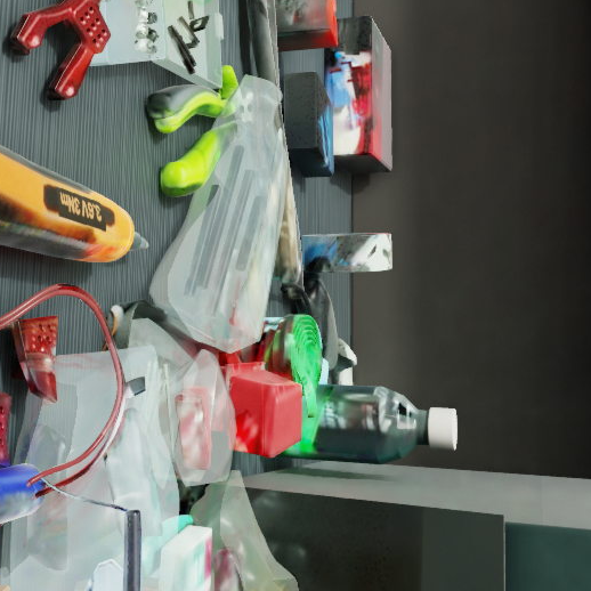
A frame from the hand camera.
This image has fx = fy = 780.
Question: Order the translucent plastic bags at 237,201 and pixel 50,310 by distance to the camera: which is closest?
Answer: pixel 50,310

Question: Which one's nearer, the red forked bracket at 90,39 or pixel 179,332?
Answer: the red forked bracket at 90,39

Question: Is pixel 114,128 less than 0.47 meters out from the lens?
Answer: yes

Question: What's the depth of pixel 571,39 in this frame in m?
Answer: about 0.747 meters

